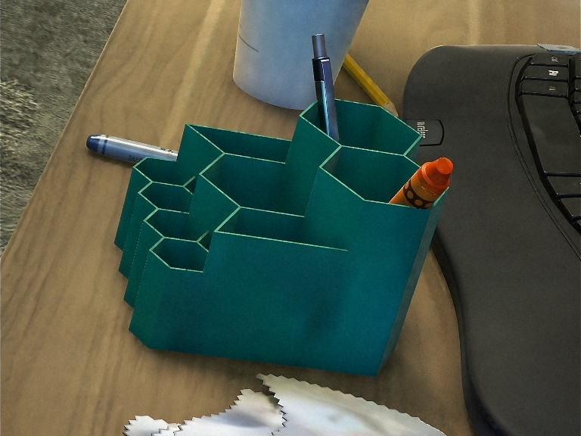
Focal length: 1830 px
Q1. Distance of the green hexagonal pen holder at 294,254 relative to the ballpoint pen at 321,74? I need it in cm.
A1. 11.1

Q2. Which of these is closer to the viewer: the surface at 125,62 or the green hexagonal pen holder at 294,254?
A2. green hexagonal pen holder at 294,254

Q3. How far would I have to move to get from the surface at 422,143 to the surface at 318,386 in a straight line? I need it in cm.
A3. 26.7

Q4. More than 40 cm between the camera and the ballpoint pen at 321,74?
A4. Yep.

Q5. What is the depth value of the surface at 277,86? I need it in cm.
A5. 105.1

Q6. At what distance from the camera does the surface at 422,143 appear? I need it in cm.
A6. 101.5

